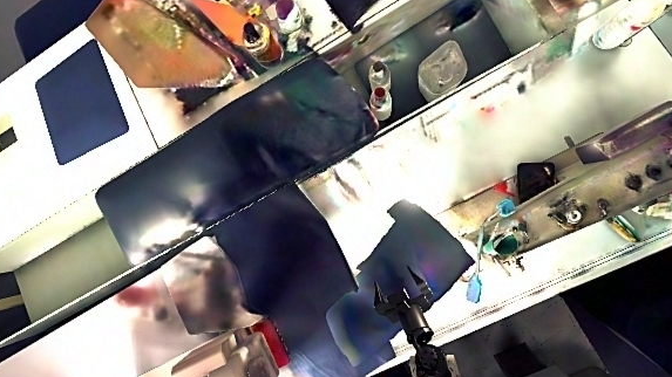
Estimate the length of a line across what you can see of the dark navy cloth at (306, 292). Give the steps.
Physical size ≈ 29.2 cm
Edges: (265, 314), (351, 269)
Apparent size = √((351 - 265)² + (314 - 269)²) = 97 px
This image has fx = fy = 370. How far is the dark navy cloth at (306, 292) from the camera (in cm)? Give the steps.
Distance from the camera = focal length · physical size / apparent size = 370 · 29.2 / 97 = 111.4 cm
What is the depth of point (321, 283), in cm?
104.8
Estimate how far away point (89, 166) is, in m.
1.27
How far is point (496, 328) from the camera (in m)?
1.35
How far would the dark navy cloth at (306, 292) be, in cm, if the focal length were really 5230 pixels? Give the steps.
Distance from the camera = focal length · physical size / apparent size = 5230 · 29.2 / 97 = 1574.4 cm
